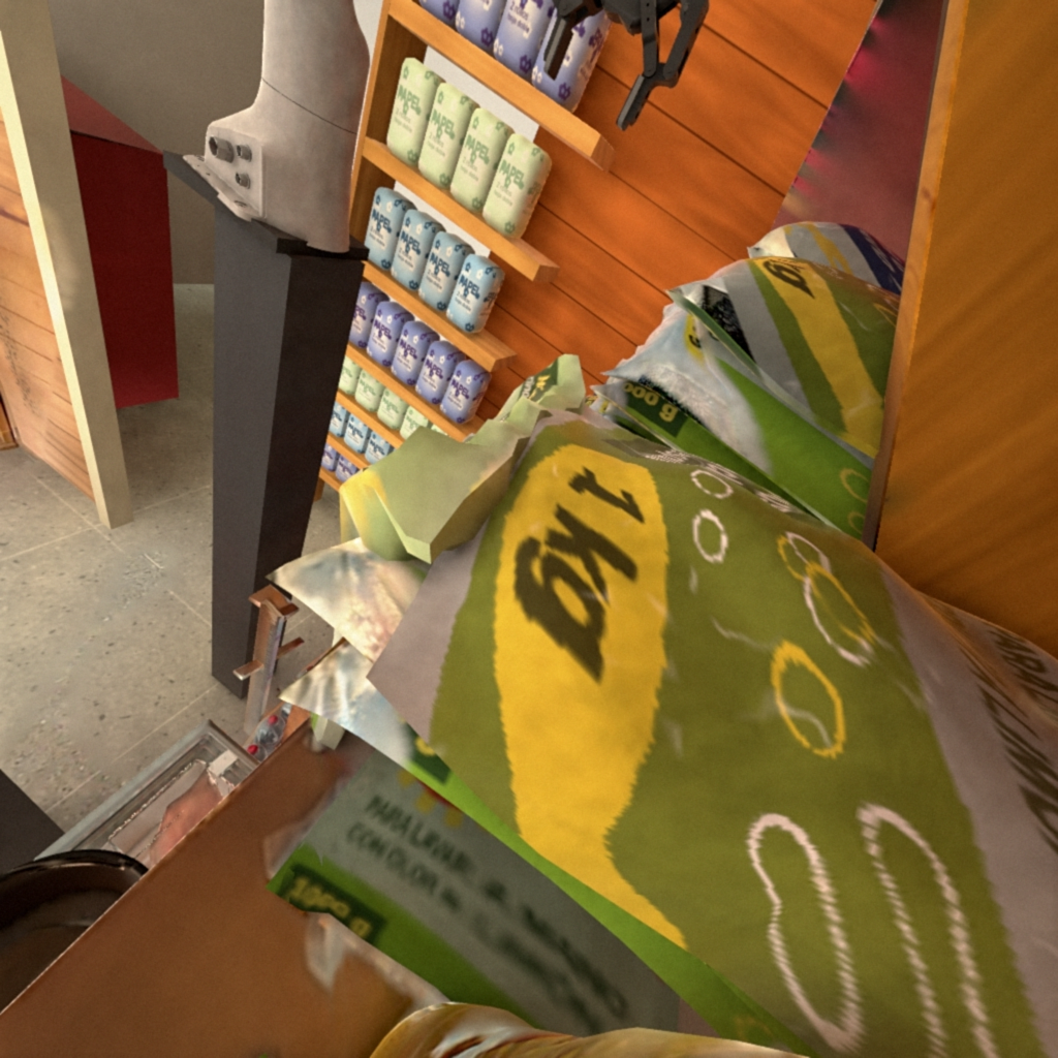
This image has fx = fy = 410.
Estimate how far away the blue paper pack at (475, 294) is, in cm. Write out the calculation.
Physical size ≈ 12.3 cm
Endpoints: (455, 286), (494, 301)
Size in the image = √((494 − 455)² + (301 − 286)²) = 42 px
Depth = focal length × physical size ÷ size in the image = 410 × 12.3 ÷ 42 = 120.1 cm
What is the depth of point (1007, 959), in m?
0.069
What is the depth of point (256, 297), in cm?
61.9
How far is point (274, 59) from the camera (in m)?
0.473
